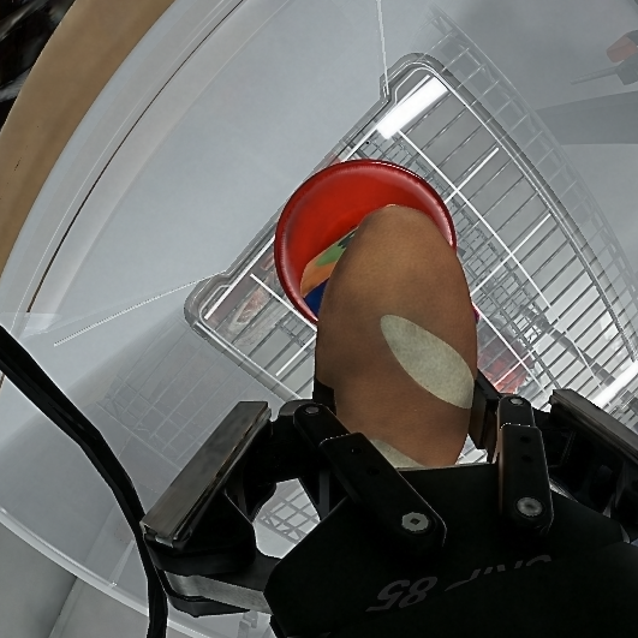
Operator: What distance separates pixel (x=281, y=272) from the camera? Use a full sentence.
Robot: The z-distance from the camera to pixel (x=281, y=272) is 34.1 cm.
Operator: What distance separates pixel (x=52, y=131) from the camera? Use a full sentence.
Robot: The z-distance from the camera to pixel (x=52, y=131) is 13.3 cm.
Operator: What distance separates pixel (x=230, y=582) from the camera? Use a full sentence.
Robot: The z-distance from the camera to pixel (x=230, y=582) is 6.8 cm.
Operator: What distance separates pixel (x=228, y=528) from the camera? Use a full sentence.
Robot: The z-distance from the camera to pixel (x=228, y=528) is 7.5 cm.
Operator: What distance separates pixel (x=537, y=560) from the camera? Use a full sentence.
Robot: The z-distance from the camera to pixel (x=537, y=560) is 6.1 cm.
